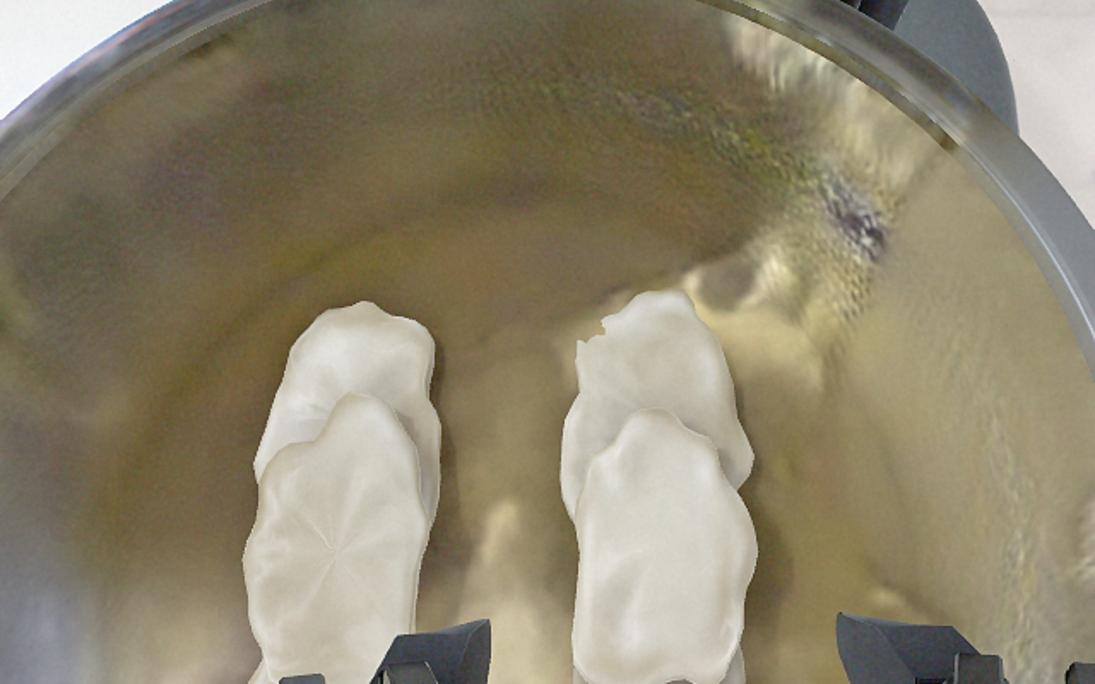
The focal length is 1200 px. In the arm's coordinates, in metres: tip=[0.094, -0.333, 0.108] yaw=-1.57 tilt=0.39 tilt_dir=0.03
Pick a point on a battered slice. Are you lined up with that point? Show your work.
Battered slice: at (637, 495)
Spot straight below the gripper: (653, 662)
Offset right in the image ~ -0.003 m
Offset up in the image ~ 0.043 m
Image right, in the arm's axes = (cos(yaw), sin(yaw)) = (cos(-1.57), sin(-1.57)) = (0.001, -1.000)
Image up, in the arm's axes = (-sin(yaw), cos(yaw)) = (1.000, 0.001)
Move = offset right * image right + offset up * image up = -0.003 * (0.001, -1.000) + 0.043 * (1.000, 0.001) = (0.043, 0.003) m
Goal = tip + move = (0.094, -0.333) + (0.043, 0.003) = (0.137, -0.330) m
Distance to move = sqrt(0.043**2 + 0.003**2) = 0.043 m
Lined up (within 0.02 m)? 0.043 >= 0.02, so no
